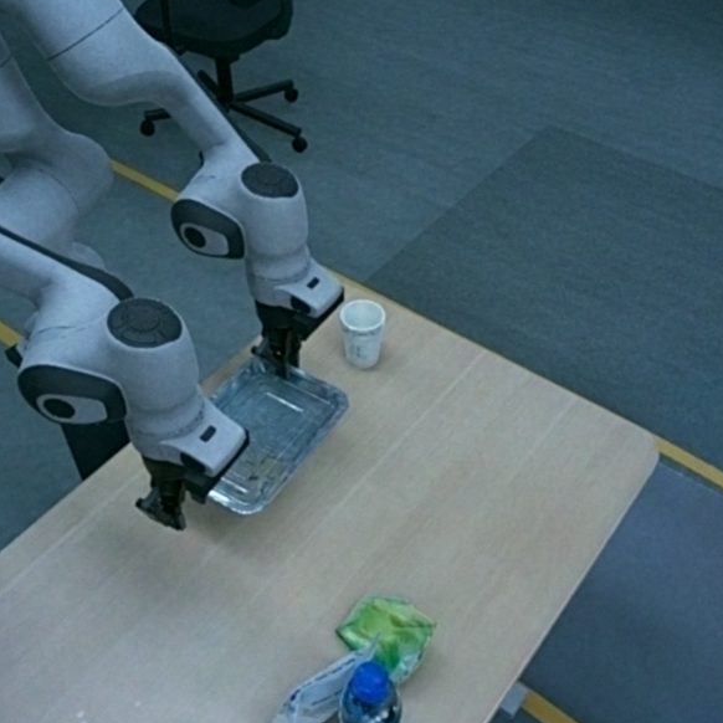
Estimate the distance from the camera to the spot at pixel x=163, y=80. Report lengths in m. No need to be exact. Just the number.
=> 1.1
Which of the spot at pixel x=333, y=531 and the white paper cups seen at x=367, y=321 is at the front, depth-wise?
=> spot at pixel x=333, y=531
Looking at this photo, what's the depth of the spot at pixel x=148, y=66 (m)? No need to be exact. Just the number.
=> 1.1
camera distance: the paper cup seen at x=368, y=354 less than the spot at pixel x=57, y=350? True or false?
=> False.
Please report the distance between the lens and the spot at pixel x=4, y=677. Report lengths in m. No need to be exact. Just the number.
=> 1.1
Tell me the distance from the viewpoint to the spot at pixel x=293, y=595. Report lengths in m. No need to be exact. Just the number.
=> 1.2
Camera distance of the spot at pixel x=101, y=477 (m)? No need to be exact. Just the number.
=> 1.4
